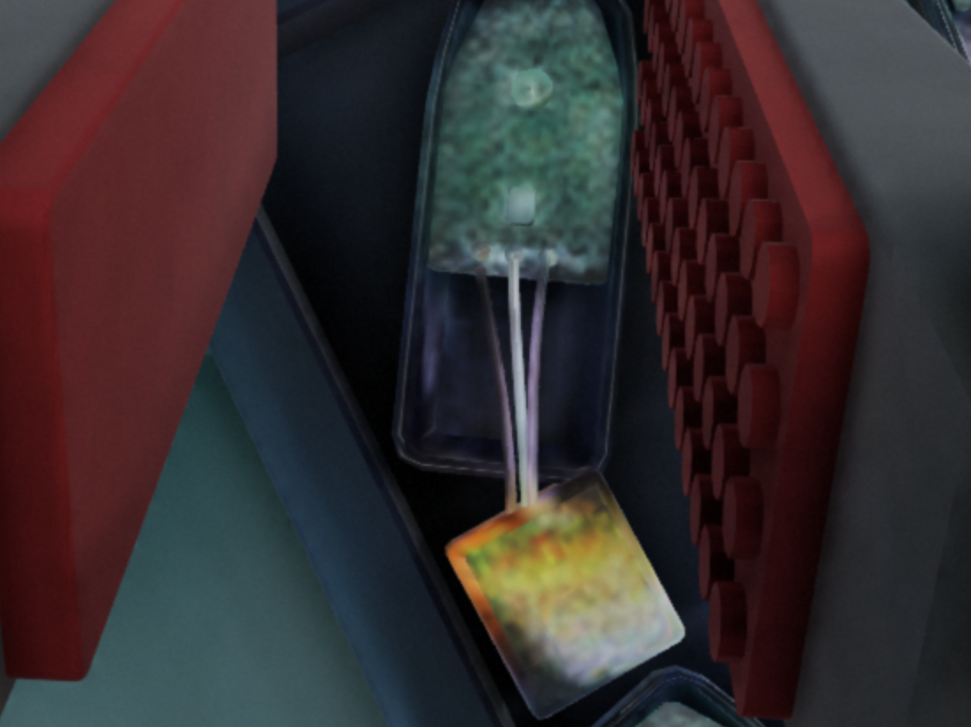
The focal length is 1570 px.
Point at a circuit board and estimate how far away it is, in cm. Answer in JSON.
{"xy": [500, 117], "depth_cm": 14.4}
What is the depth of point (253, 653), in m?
0.16
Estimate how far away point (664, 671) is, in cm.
13.9
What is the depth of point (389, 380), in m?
0.15
